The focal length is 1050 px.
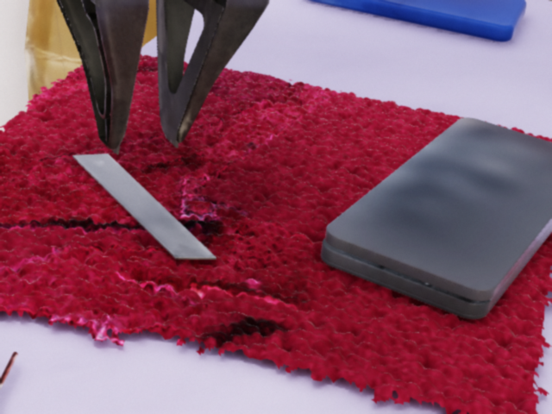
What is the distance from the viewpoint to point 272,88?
0.59 m

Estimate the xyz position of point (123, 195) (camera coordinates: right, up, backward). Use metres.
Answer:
(-0.065, 0.005, -0.453)

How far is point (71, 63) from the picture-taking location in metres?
1.06

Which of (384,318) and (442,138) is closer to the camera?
(384,318)

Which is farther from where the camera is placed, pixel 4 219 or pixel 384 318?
pixel 4 219

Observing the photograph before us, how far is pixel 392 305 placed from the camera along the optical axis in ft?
1.33

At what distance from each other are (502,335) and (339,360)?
0.07 metres

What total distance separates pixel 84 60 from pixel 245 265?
0.10m

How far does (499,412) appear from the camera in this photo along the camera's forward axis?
351 mm

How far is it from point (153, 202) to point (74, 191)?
3.5cm

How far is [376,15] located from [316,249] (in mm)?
348

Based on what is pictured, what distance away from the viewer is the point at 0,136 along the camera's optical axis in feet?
1.62

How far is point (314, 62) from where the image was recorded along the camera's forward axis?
646 mm

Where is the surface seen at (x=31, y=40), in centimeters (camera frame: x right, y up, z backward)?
(-24.9, 16.9, -107.4)

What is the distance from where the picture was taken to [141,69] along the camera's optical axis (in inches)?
23.17

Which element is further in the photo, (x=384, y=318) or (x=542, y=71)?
(x=542, y=71)

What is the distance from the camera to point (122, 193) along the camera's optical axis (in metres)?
0.45

